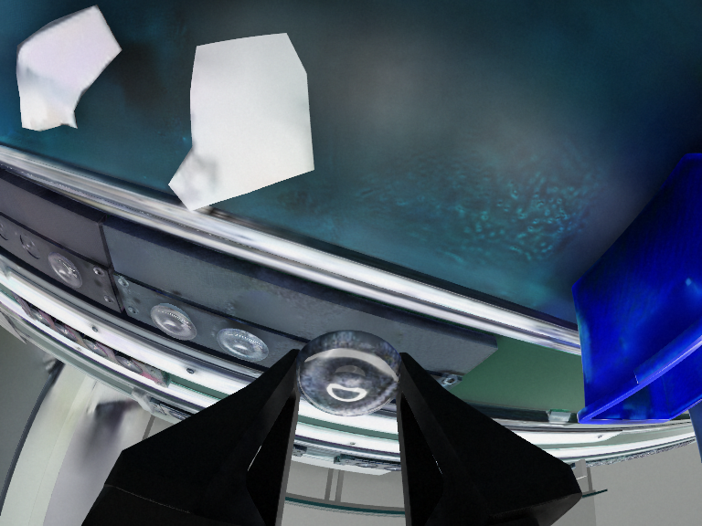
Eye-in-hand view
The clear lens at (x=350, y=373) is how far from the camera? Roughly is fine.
Approx. 10 centimeters.
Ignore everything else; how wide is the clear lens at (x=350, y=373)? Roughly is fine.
Approx. 3 centimeters.
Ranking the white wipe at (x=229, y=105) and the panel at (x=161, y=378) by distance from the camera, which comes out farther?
The panel.
